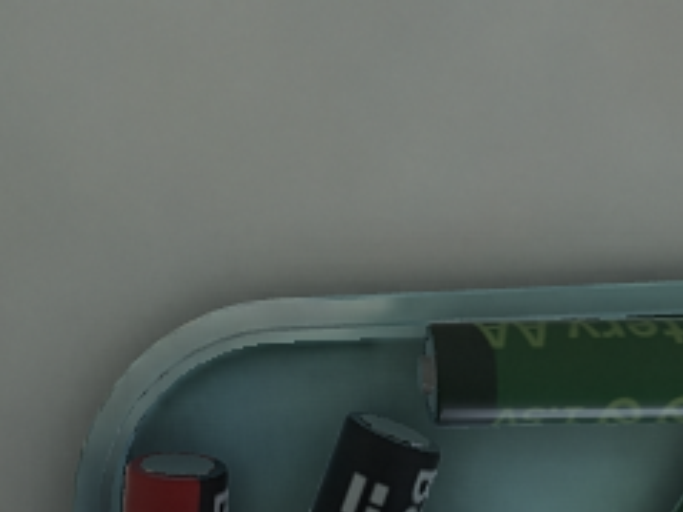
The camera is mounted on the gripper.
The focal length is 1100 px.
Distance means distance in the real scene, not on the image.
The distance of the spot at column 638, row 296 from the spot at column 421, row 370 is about 0.033m.
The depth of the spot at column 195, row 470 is 0.149m.
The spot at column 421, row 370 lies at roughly 0.151m from the camera.
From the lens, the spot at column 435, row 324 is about 0.151m away.
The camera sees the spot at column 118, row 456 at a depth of 0.153m.
